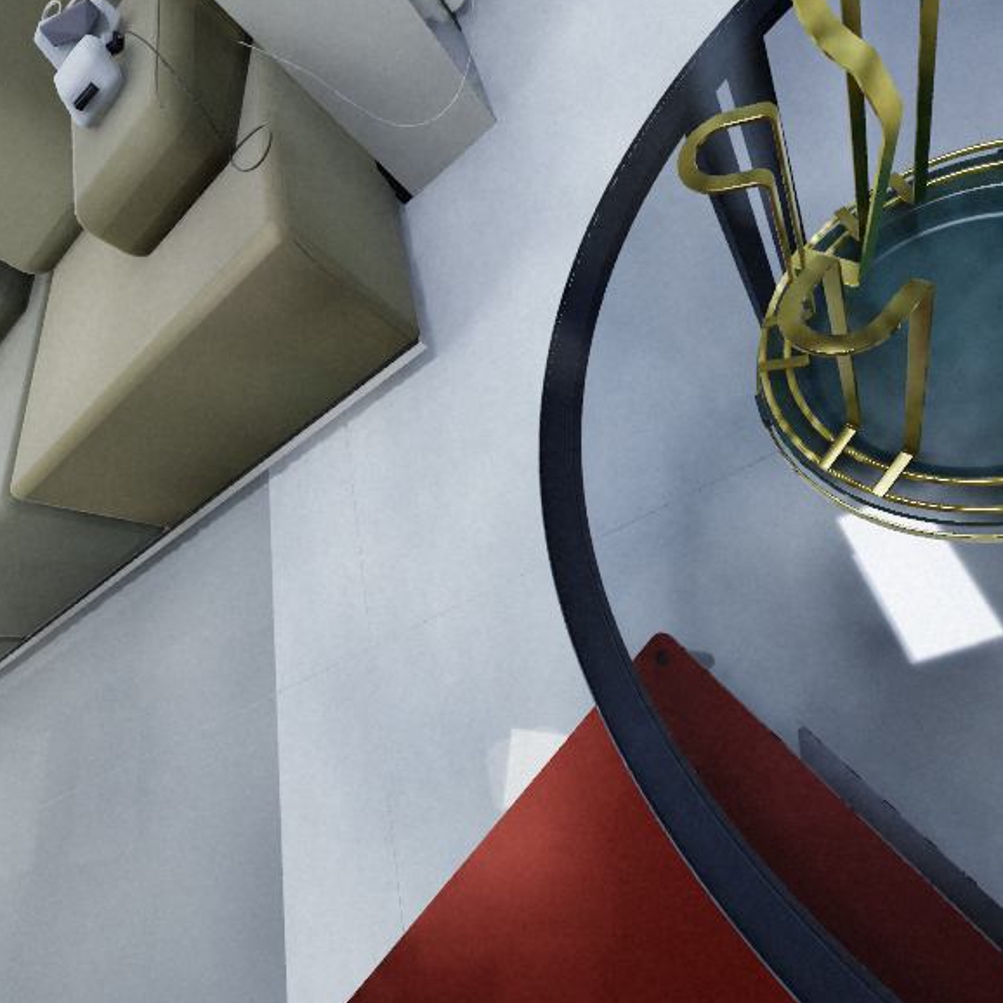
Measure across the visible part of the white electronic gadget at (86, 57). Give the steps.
Actual span ≈ 13.1 cm
Edges: (57, 71), (124, 40)
Apparent span = sqrt((124 - 57)^2 + (71 - 40)^2) = 74 px
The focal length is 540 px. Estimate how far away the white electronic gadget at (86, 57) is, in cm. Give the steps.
Distance = focal length * actual span / apparent span = 540 * 13.1 / 74 = 95.6 cm
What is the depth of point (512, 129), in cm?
124.7
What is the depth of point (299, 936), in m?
0.971
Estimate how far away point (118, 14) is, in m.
1.005
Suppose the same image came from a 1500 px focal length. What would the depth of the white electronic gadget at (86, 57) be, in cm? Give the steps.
Distance = focal length * actual span / apparent span = 1500 * 13.1 / 74 = 265.5 cm
